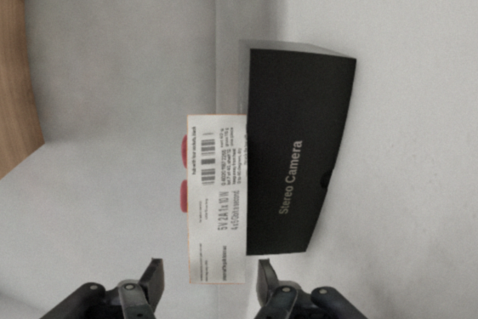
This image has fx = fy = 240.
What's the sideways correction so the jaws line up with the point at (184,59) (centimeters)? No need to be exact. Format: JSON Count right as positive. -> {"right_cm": -5}
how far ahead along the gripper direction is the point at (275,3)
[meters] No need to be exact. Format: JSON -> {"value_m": 0.18}
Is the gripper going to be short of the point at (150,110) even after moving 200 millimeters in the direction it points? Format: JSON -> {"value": true}
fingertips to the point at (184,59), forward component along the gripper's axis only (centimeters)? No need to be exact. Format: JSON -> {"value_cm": 23}
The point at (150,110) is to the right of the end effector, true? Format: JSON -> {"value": false}
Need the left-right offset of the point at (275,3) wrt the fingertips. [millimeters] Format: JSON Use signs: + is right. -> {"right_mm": 97}
